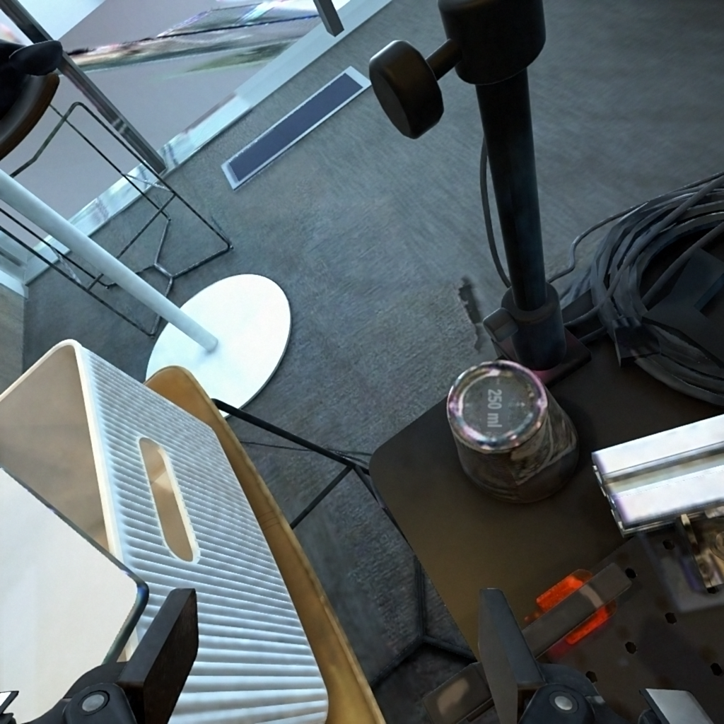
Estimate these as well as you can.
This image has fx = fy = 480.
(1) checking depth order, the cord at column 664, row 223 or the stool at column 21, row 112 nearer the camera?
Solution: the cord
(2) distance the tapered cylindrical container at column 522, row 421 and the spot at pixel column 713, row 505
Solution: about 9 cm
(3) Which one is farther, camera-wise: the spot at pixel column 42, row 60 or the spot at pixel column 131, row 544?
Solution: the spot at pixel column 42, row 60
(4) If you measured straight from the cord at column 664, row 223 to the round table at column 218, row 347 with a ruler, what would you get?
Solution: about 147 cm
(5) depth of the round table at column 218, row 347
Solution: about 162 cm
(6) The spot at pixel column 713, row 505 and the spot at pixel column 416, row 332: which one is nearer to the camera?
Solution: the spot at pixel column 713, row 505
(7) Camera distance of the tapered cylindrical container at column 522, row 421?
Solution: about 25 cm
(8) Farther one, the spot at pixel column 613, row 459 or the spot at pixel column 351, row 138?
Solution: the spot at pixel column 351, row 138
